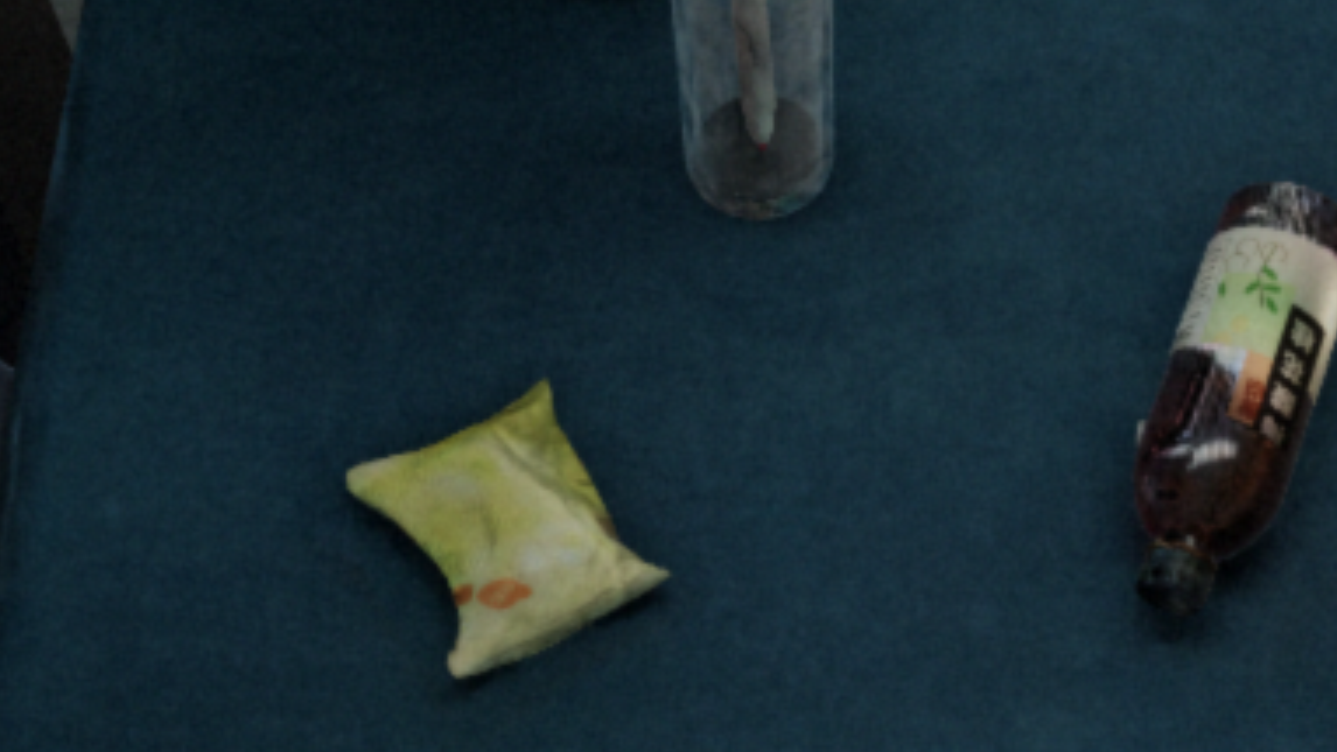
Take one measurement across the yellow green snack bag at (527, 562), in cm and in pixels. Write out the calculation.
Actual span ≈ 9.9 cm
Endpoints: (456, 433), (567, 636)
Apparent span = √((567 − 456)² + (636 − 433)²) = 231 px
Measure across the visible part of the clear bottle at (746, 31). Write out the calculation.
Actual span ≈ 6.5 cm
Endpoints: (675, 31), (833, 31)
Apparent span = 833 − 675 = 158 px
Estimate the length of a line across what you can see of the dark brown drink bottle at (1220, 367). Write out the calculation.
Actual span ≈ 6.4 cm
Endpoints: (1169, 351), (1315, 398)
Apparent span = √((1315 − 1169)² + (398 − 351)²) = 153 px
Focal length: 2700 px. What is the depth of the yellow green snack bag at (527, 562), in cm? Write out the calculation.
Depth = focal length × actual span ÷ apparent span = 2700 × 9.9 ÷ 231 = 115.7 cm
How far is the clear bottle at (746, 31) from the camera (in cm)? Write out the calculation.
Depth = focal length × actual span ÷ apparent span = 2700 × 6.5 ÷ 158 = 111.1 cm
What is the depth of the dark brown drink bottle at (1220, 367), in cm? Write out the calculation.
Depth = focal length × actual span ÷ apparent span = 2700 × 6.4 ÷ 153 = 112.9 cm
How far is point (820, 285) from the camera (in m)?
1.19
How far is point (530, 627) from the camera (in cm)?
107.9
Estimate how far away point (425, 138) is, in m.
1.23
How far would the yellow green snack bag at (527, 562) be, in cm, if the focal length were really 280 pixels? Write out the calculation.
Depth = focal length × actual span ÷ apparent span = 280 × 9.9 ÷ 231 = 12.0 cm
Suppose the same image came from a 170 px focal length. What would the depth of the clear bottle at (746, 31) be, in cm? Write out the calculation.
Depth = focal length × actual span ÷ apparent span = 170 × 6.5 ÷ 158 = 7.0 cm
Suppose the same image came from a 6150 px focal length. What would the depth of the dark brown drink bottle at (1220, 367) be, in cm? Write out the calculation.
Depth = focal length × actual span ÷ apparent span = 6150 × 6.4 ÷ 153 = 257.3 cm
